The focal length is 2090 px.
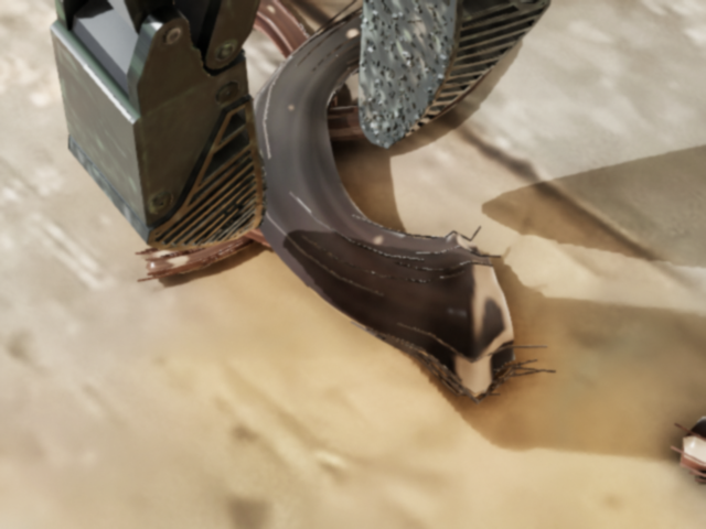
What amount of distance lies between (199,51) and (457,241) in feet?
0.36

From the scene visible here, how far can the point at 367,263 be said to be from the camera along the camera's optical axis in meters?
0.44

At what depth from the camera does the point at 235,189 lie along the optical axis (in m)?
0.39

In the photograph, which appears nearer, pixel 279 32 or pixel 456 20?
pixel 456 20

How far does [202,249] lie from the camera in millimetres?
457

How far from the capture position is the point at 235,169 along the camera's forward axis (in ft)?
1.27

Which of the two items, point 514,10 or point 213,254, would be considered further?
point 213,254

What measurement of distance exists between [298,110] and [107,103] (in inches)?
4.05

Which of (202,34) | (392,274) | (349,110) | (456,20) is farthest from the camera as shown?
(349,110)

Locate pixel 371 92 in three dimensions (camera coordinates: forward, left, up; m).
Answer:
(0.439, -0.004, 0.036)

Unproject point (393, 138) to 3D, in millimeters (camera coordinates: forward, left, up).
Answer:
(439, -8, 26)

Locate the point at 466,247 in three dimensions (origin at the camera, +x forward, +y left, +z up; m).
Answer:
(0.448, -0.024, 0.004)

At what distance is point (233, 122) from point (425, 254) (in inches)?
3.18

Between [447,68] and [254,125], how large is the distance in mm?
49

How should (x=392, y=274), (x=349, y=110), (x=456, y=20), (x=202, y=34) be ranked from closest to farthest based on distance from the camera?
1. (x=202, y=34)
2. (x=456, y=20)
3. (x=392, y=274)
4. (x=349, y=110)

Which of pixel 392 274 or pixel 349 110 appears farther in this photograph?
pixel 349 110

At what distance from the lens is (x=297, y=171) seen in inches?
17.81

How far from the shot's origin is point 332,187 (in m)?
0.45

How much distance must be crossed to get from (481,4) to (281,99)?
0.07m

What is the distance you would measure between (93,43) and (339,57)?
0.12 meters

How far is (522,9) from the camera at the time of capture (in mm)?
410

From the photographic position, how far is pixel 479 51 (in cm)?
41.4

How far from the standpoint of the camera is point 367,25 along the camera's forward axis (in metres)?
0.43
